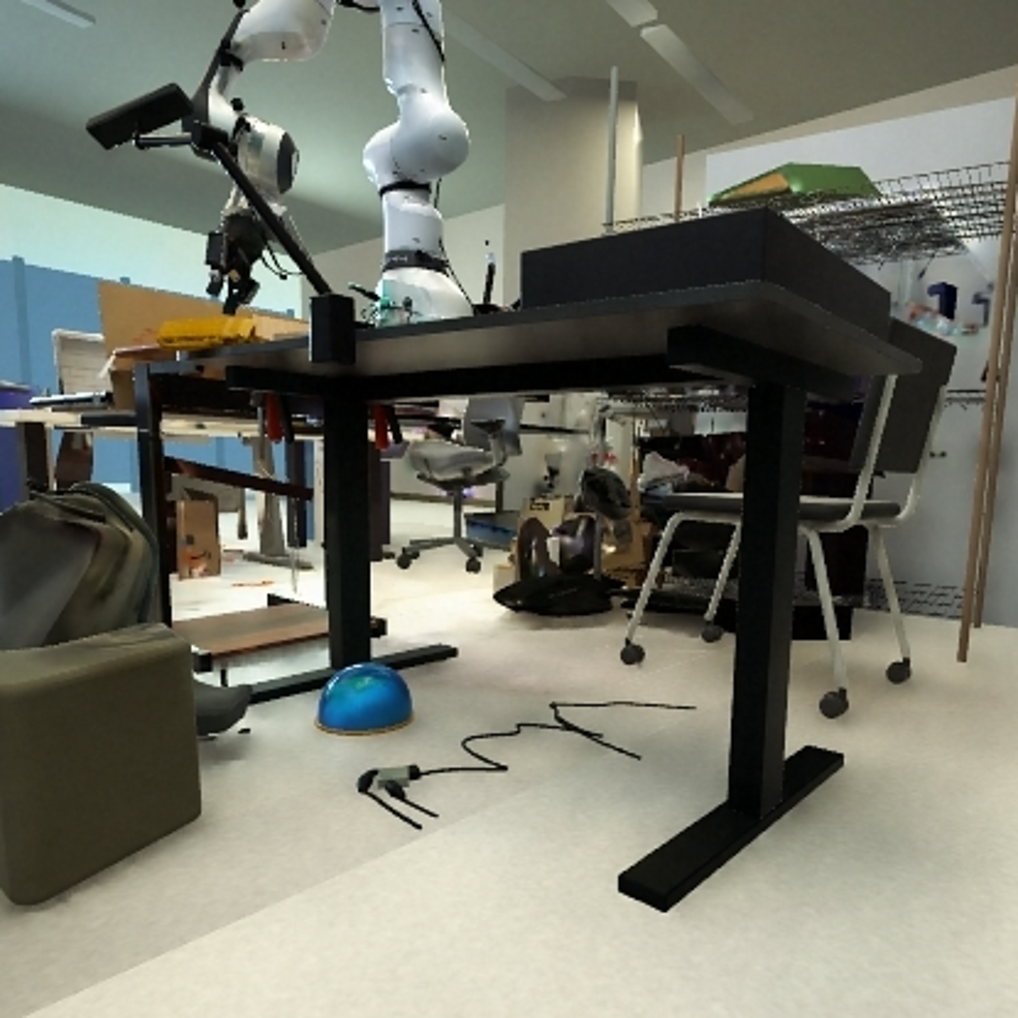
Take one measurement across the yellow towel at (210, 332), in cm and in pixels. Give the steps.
Physical span: about 17.3 cm
Endpoints: (157, 336), (254, 330)
Span in pixels = sqrt((254 - 157)^2 + (336 - 330)^2) = 97 px
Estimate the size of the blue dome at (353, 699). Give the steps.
Physical span: about 16.3 cm
Endpoints: (321, 699), (411, 699)
Span in pixels = 411 - 321 = 90 px
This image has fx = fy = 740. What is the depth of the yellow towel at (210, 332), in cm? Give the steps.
Depth = focal length * physical span / span in pixels = 740 * 17.3 / 97 = 132.0 cm
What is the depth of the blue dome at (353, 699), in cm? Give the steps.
Depth = focal length * physical span / span in pixels = 740 * 16.3 / 90 = 134.0 cm
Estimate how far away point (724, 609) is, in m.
2.358
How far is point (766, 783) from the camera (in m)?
1.057
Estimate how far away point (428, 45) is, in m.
1.350
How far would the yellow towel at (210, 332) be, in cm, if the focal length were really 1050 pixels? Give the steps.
Depth = focal length * physical span / span in pixels = 1050 * 17.3 / 97 = 187.3 cm
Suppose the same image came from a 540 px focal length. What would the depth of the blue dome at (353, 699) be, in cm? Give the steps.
Depth = focal length * physical span / span in pixels = 540 * 16.3 / 90 = 97.8 cm
